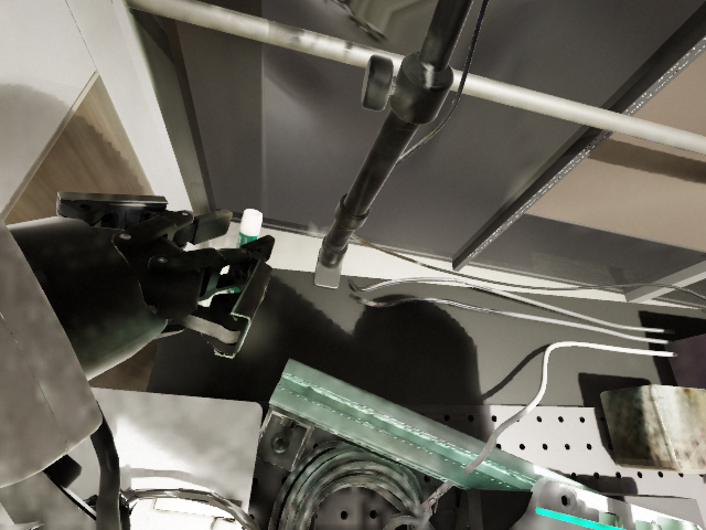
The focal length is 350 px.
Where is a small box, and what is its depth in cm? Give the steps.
Location: (662, 416)
Edge pixels: (653, 384), (653, 470)
Span in the image = 470 − 384 = 86 px
Actual span ≈ 7.6 cm
Distance from the camera = focal length × actual span / span in the image = 350 × 7.6 / 86 = 30.9 cm
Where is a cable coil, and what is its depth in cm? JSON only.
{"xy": [396, 480], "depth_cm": 30.5}
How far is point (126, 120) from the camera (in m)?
0.682
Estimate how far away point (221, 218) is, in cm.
27.4
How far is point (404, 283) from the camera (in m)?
0.416
